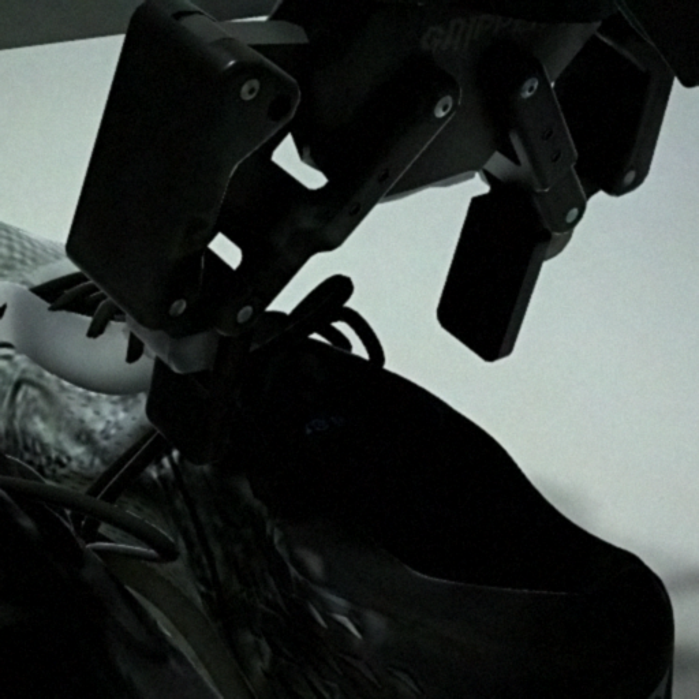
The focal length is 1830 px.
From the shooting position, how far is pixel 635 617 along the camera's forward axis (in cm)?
36.4

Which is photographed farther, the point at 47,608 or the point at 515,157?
the point at 515,157

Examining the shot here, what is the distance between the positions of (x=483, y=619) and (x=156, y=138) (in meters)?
0.119

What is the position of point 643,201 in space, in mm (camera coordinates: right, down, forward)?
(120, -60, 744)

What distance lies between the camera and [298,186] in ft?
1.190

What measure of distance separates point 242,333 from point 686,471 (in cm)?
26.2

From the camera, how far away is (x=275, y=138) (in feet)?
1.251

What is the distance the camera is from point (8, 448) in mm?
452

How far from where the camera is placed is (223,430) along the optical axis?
1.274 feet

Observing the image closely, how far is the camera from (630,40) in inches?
15.84

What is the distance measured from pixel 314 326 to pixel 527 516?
0.069m

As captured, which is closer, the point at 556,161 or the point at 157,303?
the point at 157,303

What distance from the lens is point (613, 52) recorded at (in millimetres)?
435

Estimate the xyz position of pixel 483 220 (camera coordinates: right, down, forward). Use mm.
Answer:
(32, -31, 440)

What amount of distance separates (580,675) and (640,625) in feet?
0.052

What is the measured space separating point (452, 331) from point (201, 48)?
0.151 m

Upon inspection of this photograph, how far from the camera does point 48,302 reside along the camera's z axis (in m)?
0.483

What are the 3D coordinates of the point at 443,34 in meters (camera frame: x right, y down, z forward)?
(0.018, -0.062, 0.359)

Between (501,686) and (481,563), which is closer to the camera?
(501,686)

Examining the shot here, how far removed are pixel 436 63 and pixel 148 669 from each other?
0.131 metres

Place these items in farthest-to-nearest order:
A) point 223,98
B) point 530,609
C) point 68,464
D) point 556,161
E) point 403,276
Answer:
1. point 403,276
2. point 68,464
3. point 556,161
4. point 530,609
5. point 223,98

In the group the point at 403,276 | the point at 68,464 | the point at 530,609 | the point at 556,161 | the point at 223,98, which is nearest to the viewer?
the point at 223,98

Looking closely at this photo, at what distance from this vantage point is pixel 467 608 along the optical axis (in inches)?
14.81
